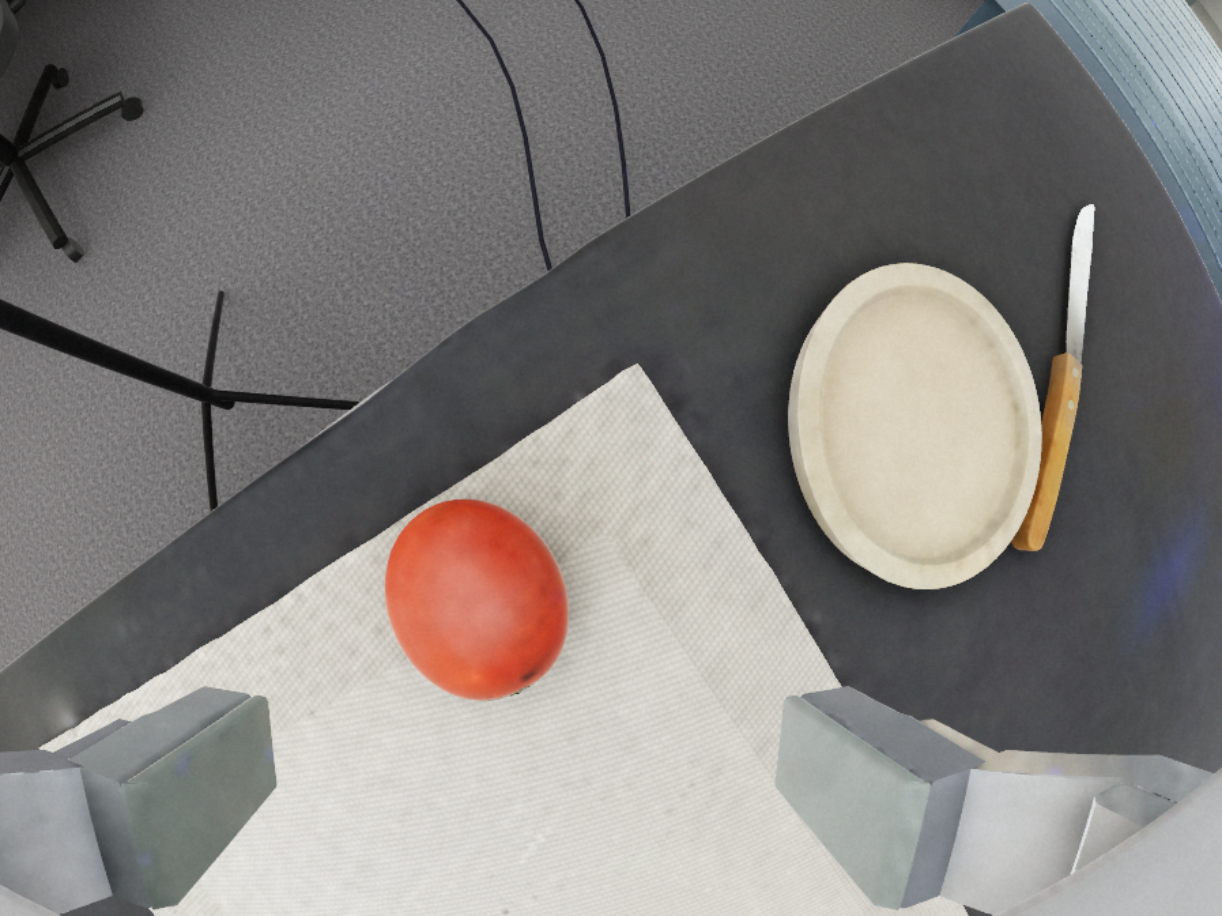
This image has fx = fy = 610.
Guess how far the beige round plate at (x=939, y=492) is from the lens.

20.1 cm

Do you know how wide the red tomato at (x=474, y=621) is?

5.2 cm

